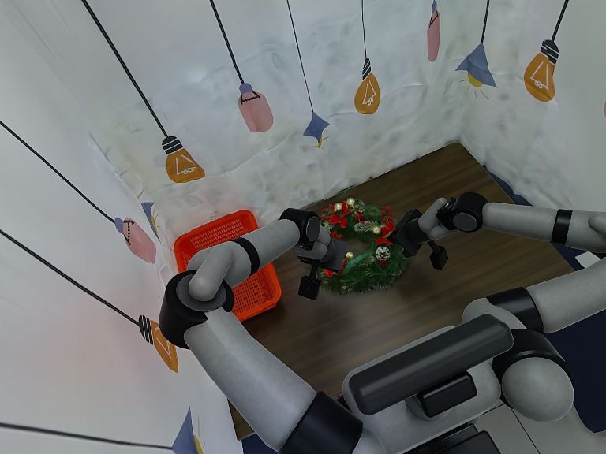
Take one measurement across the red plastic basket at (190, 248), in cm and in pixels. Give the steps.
Actual size ≈ 26.0 cm
Edge pixels: (175, 257), (252, 213)
Apparent size = √((252 - 175)² + (257 - 213)²) = 89 px
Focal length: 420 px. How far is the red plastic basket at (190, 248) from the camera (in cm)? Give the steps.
Depth = focal length × actual size / apparent size = 420 × 26.0 / 89 = 122.7 cm
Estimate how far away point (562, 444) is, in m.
1.522
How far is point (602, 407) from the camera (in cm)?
135.2
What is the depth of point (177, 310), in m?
0.497
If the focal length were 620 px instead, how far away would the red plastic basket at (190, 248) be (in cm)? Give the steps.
Depth = focal length × actual size / apparent size = 620 × 26.0 / 89 = 181.1 cm
